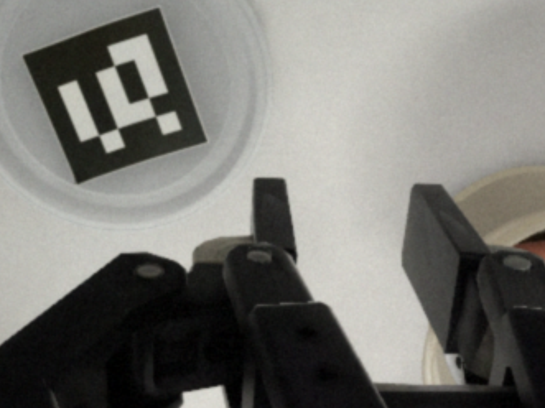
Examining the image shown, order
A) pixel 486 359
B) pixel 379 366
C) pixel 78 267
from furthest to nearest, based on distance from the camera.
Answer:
pixel 379 366 > pixel 78 267 > pixel 486 359

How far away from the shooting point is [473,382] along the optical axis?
13.5cm

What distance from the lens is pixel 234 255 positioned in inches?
4.91

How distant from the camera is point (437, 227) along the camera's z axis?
151 mm

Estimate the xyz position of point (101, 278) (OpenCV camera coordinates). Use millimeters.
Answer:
(-27, 12, 115)

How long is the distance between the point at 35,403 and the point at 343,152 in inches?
8.83

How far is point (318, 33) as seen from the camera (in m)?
0.281

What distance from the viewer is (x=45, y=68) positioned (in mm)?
274

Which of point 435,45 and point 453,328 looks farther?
point 435,45

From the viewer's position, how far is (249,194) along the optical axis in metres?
0.306

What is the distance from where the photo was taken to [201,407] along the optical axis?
347 millimetres

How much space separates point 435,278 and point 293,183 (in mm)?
157

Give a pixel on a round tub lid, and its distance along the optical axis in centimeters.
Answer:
(69,28), 27.1 centimeters

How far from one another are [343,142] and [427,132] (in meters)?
0.034

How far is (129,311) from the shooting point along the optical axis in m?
0.109

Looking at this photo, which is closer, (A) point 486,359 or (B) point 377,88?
(A) point 486,359

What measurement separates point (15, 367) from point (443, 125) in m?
0.233

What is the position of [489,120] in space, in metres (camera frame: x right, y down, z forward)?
(0.086, -0.033, 0.297)
